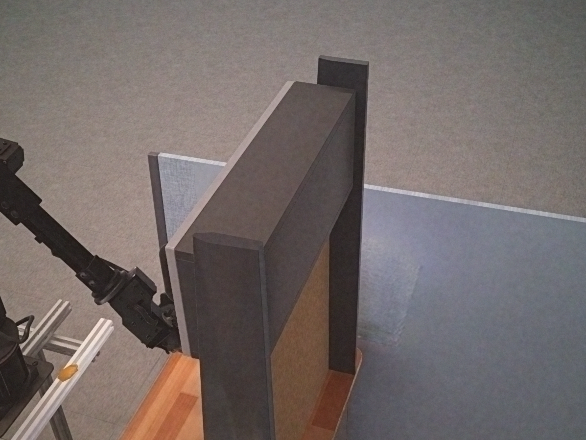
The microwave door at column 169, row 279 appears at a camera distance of 72.2 cm.
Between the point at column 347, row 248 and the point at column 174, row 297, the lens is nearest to the point at column 174, row 297.
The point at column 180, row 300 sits 68.2 cm from the camera.
